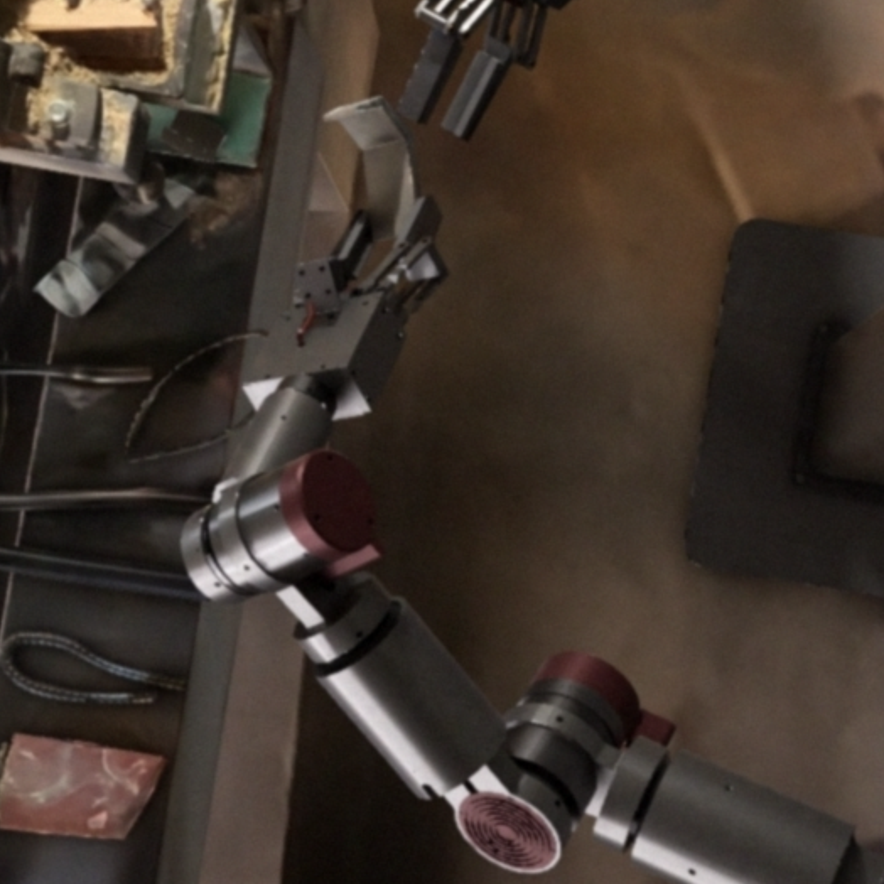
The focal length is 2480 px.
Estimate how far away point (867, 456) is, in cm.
248.0
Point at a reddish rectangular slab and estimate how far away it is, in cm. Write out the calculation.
Pixel: (122, 786)
Endpoints: (73, 834), (85, 742)
Size in the image = sqrt((85 - 73)^2 + (834 - 742)^2) = 93 px
Physical size: about 7.4 cm
Depth = focal length * physical size / size in the image = 2480 * 7.4 / 93 = 197.3 cm
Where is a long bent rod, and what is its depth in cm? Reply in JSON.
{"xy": [103, 498], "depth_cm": 201.5}
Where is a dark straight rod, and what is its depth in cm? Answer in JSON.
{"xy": [61, 569], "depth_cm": 200.3}
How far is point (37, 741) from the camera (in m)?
2.004
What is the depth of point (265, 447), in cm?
156.2
